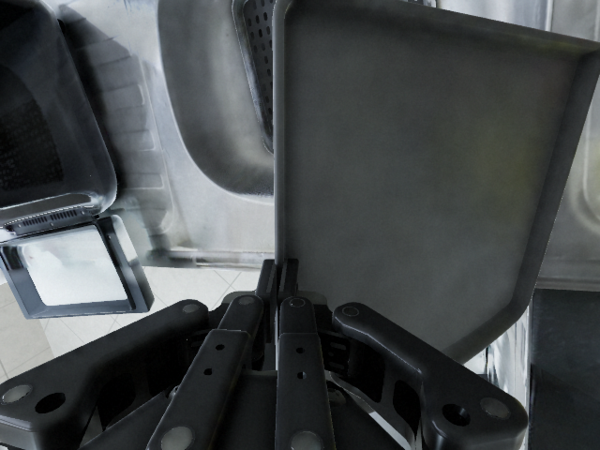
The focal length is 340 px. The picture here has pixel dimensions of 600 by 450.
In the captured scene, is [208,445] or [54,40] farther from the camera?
[54,40]

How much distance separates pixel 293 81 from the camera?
142mm

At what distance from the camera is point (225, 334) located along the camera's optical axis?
9.7cm

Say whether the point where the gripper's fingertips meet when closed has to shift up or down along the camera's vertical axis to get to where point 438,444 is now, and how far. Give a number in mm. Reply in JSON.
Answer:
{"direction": "down", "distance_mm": 22}

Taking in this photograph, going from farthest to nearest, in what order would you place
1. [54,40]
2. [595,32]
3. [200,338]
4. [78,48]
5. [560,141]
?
[78,48] → [54,40] → [595,32] → [560,141] → [200,338]

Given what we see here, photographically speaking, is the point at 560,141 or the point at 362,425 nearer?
the point at 362,425

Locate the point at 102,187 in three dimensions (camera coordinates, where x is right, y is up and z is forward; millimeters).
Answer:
(-283, 53, 487)

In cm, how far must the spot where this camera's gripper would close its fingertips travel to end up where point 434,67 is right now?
13.6

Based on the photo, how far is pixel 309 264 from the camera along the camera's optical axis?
180 millimetres

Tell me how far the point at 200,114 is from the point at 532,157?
1.392ft

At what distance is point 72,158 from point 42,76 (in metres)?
0.104

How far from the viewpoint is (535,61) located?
8.69 inches

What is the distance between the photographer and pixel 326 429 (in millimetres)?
69

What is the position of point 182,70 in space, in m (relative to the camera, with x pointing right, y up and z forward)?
(-0.165, 0.216, 0.475)

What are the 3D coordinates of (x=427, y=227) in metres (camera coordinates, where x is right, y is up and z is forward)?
(0.082, -0.002, 0.218)

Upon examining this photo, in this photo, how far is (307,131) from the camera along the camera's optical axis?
153 millimetres

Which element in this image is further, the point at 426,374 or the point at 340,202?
the point at 340,202

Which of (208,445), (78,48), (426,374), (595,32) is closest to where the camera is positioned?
(208,445)

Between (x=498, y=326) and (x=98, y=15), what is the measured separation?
0.609m

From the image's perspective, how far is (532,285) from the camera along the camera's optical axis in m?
0.305

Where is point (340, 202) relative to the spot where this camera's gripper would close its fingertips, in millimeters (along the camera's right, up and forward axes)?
(30, 37, 10)

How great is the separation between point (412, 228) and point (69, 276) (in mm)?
601

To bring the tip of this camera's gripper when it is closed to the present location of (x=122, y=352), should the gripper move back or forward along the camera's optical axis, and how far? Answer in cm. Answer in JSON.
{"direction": "back", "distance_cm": 7.1}

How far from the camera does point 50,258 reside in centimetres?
58.6

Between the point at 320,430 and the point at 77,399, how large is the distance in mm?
57

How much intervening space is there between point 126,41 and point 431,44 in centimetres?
44.5

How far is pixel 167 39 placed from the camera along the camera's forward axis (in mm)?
449
